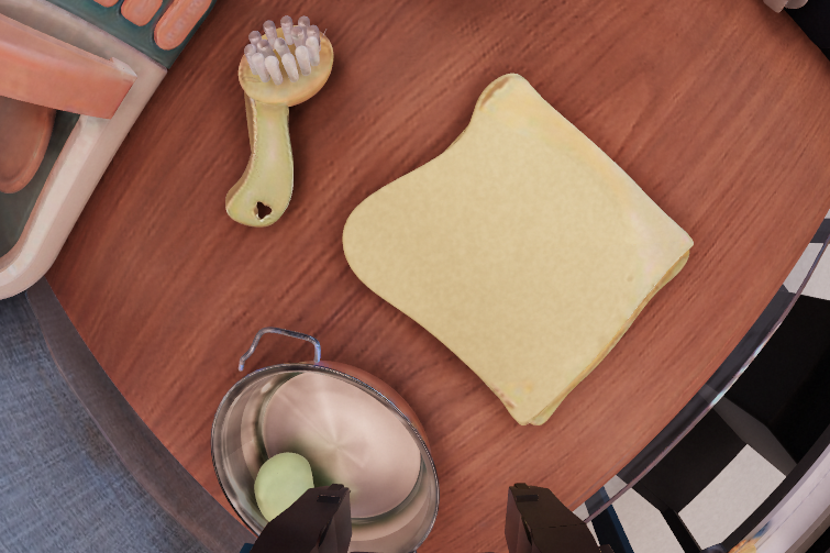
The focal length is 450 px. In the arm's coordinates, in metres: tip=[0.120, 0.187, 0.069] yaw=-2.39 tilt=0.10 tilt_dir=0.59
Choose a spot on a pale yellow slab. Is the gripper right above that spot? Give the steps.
Pale yellow slab: at (519, 301)
Going straight down, the gripper lands at: (434, 477)
Offset right in the image ≈ 0.030 m
Offset up in the image ≈ 0.064 m
Image right, in the arm's axes = (cos(yaw), sin(yaw)) = (cos(-2.39), sin(-2.39)) = (-0.731, -0.683)
Image up, in the arm's axes = (-sin(yaw), cos(yaw)) = (0.683, -0.731)
Move = offset right × image right + offset up × image up = 0.030 × (-0.731, -0.683) + 0.064 × (0.683, -0.731) = (0.022, -0.067) m
Target = tip + move = (0.120, 0.187) + (0.022, -0.067) = (0.142, 0.120) m
Length of the move = √(0.022² + (-0.067)²) = 0.071 m
Lined up (within 0.02 m)? 0.071 ≥ 0.02, so no
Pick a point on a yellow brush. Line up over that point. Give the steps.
Yellow brush: at (289, 76)
Going straight down, the gripper lands at: (434, 477)
Offset right in the image ≈ -0.057 m
Offset up in the image ≈ 0.150 m
Image right, in the arm's axes = (cos(yaw), sin(yaw)) = (cos(-2.39), sin(-2.39)) = (-0.731, -0.683)
Image up, in the arm's axes = (-sin(yaw), cos(yaw)) = (0.683, -0.731)
Move = offset right × image right + offset up × image up = -0.057 × (-0.731, -0.683) + 0.150 × (0.683, -0.731) = (0.144, -0.071) m
Target = tip + move = (0.120, 0.187) + (0.144, -0.071) = (0.264, 0.116) m
Length of the move = √(0.144² + (-0.071)²) = 0.161 m
Lined up before the move (within 0.02 m)? 0.161 ≥ 0.02, so no
